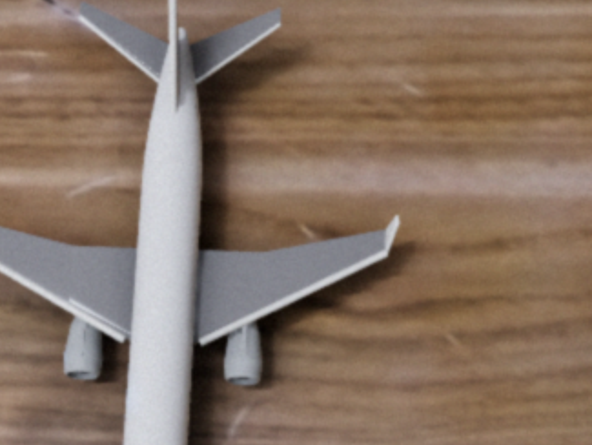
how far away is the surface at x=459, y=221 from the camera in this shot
0.338 m
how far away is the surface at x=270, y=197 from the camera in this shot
0.339 m
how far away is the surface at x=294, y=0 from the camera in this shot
0.363 m
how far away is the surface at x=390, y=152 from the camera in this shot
0.346 m
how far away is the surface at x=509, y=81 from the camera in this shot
0.355 m
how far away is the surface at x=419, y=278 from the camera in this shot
0.331 m
